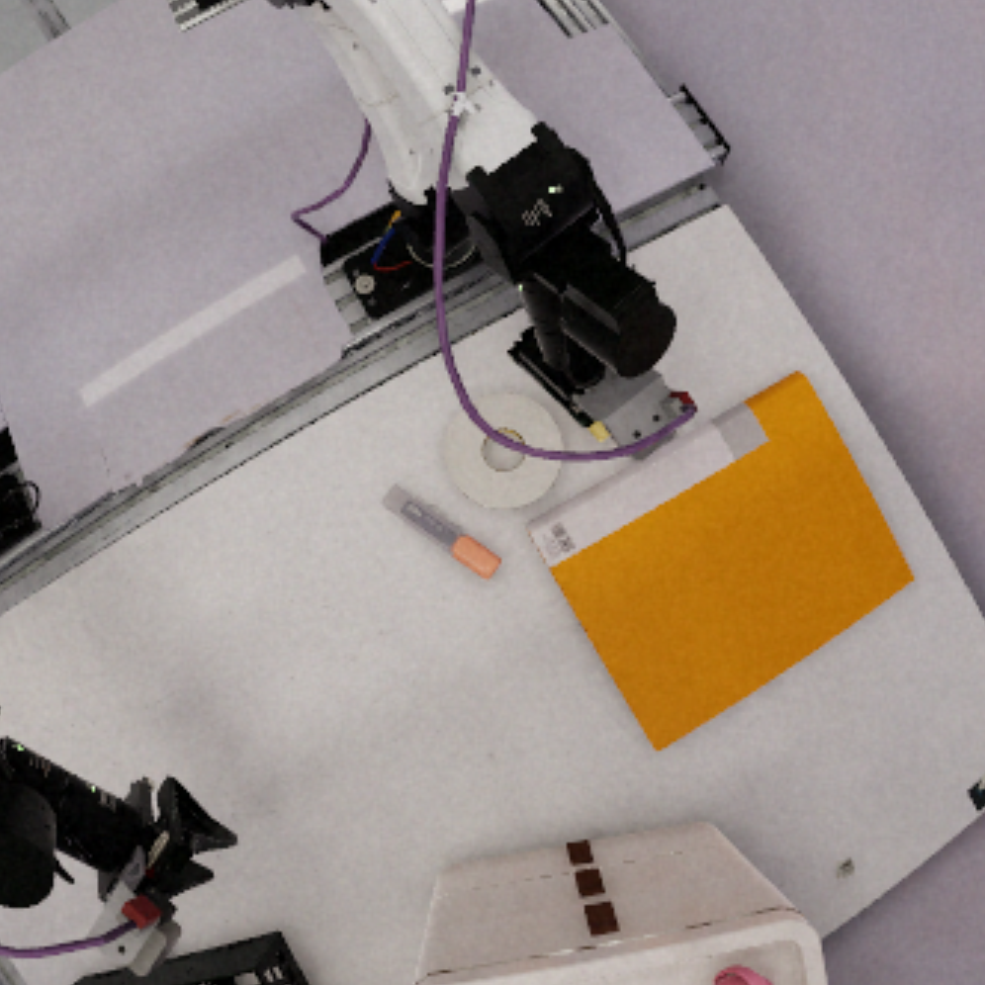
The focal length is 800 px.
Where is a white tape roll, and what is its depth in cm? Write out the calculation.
Position in the image: (526, 482)
Endpoints: (445, 443), (542, 495)
Span in pixels = sqrt((542 - 445)^2 + (495 - 443)^2) = 110 px
True span: about 10.1 cm
Distance = focal length * true span / span in pixels = 800 * 10.1 / 110 = 73.5 cm
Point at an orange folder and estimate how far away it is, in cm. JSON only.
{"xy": [713, 621], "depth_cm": 72.3}
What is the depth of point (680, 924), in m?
0.465
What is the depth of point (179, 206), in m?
0.757
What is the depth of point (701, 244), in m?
0.810
